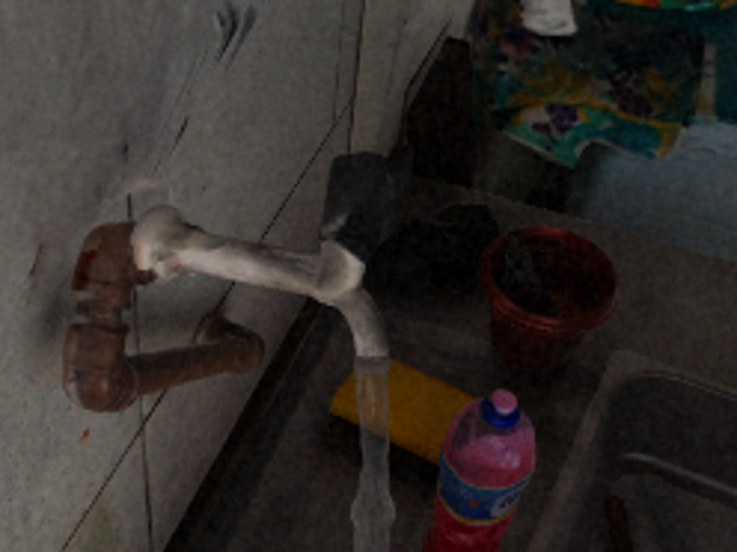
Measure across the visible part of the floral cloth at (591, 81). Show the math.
True size ~ 28.5 cm
Edges: (478, 34), (692, 124)
Size in pixels = sqrt((692 - 478)**2 + (124 - 34)**2) = 232 px
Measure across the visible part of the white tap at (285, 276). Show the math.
True size ~ 11.8 cm
Edges: (141, 213), (382, 318)
Size in pixels = sqrt((382 - 141)**2 + (318 - 213)**2) = 263 px
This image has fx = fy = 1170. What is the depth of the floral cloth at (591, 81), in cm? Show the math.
Depth = focal length * true size / size in pixels = 1170 * 28.5 / 232 = 143.7 cm
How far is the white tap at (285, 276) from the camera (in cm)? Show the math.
Depth = focal length * true size / size in pixels = 1170 * 11.8 / 263 = 52.5 cm
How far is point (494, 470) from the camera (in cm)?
78.9
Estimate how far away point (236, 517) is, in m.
0.961
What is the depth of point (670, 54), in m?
1.461
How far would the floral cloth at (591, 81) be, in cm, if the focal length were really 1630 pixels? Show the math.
Depth = focal length * true size / size in pixels = 1630 * 28.5 / 232 = 200.2 cm
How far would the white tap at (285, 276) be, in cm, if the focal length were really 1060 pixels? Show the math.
Depth = focal length * true size / size in pixels = 1060 * 11.8 / 263 = 47.6 cm
